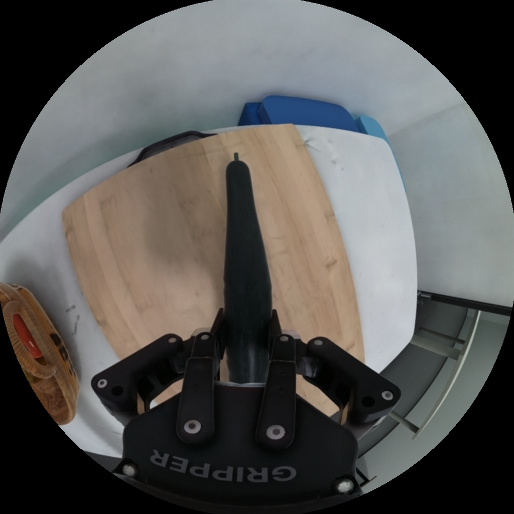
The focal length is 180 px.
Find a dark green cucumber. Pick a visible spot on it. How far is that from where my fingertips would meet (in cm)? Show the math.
Where the fingertips would meet: pixel (248, 319), depth ≈ 13.8 cm
Dark green cucumber: pixel (244, 344), depth ≈ 10.8 cm
Ahead = object depth - fingertip depth = 10.8 - 13.8 = -3.0 cm
Right of the fingertips ≈ -0.2 cm
Down from the fingertips ≈ 0.7 cm
Straight-line distance = √(ahead² + right² + down²) = √((-3.0)² + (-0.2)² + 0.7²) = 3.1 cm
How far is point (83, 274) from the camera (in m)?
0.147
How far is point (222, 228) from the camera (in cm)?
19.4
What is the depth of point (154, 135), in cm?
30.4
